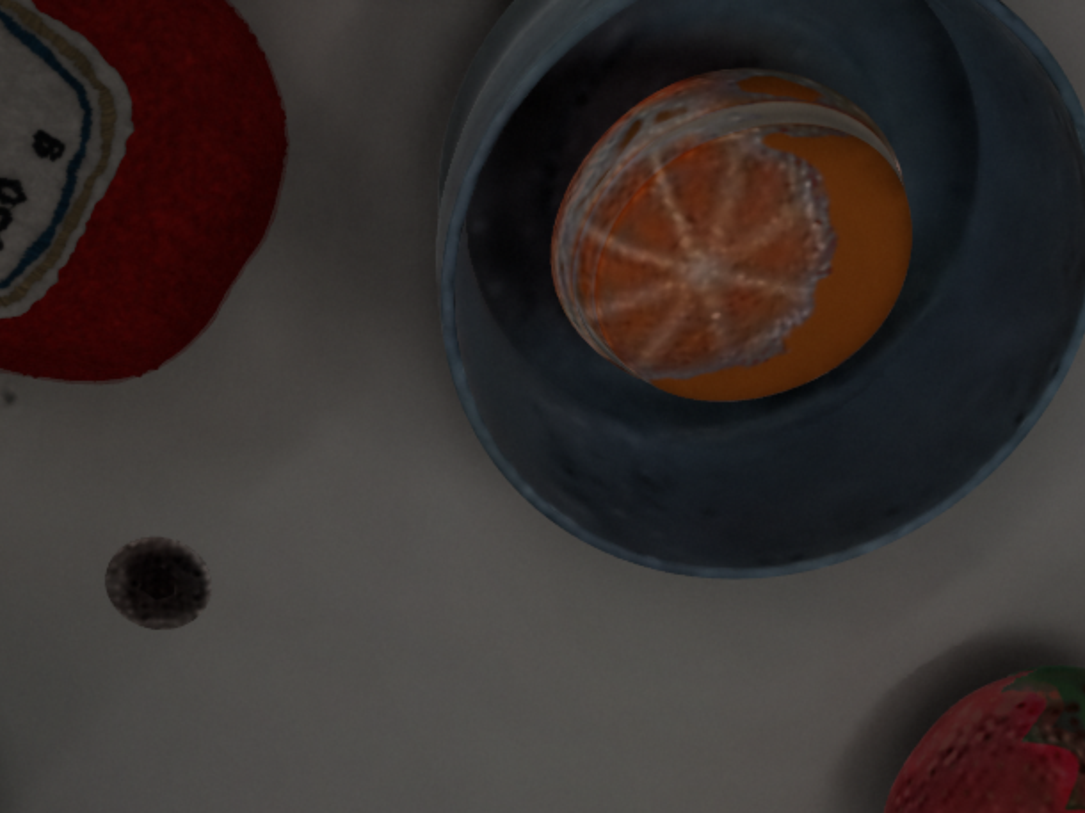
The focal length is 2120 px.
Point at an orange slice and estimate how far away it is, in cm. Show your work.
Pixel: (685, 257)
Edges: (659, 389), (814, 80)
Apparent size = sqrt((814 - 659)^2 + (389 - 80)^2) = 346 px
True size: about 5.9 cm
Depth = focal length * true size / apparent size = 2120 * 5.9 / 346 = 36.2 cm
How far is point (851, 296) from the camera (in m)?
0.371
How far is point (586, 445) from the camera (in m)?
0.399
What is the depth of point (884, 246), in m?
0.368
